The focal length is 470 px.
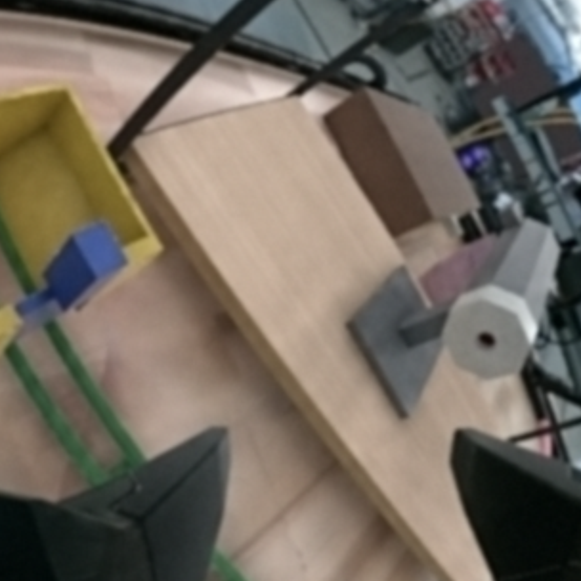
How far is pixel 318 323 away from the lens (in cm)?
26.9

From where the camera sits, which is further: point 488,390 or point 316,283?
point 488,390

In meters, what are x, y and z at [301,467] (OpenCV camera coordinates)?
(0.006, 0.108, 0.272)

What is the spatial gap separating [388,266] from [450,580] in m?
0.245

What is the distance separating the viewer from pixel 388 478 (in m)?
0.261

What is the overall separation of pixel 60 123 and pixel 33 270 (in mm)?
59

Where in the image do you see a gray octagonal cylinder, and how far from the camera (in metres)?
[513,278], 0.246 metres

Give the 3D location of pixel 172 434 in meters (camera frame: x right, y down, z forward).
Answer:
(-0.059, 0.071, 0.219)

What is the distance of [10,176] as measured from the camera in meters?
0.162

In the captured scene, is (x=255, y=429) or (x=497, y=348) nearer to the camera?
(x=497, y=348)

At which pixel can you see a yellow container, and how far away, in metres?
(0, 140), 0.153 metres

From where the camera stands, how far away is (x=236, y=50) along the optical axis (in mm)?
396

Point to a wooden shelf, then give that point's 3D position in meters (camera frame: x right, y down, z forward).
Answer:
(218, 182), at (-0.040, -0.060, 0.251)

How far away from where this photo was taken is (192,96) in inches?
13.11

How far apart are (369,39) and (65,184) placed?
0.262 metres

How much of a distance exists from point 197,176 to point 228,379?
0.113 metres

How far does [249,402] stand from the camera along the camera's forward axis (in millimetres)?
264

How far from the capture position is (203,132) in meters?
0.258

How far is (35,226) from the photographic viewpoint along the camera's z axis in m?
0.164

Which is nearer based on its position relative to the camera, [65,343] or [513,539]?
[513,539]
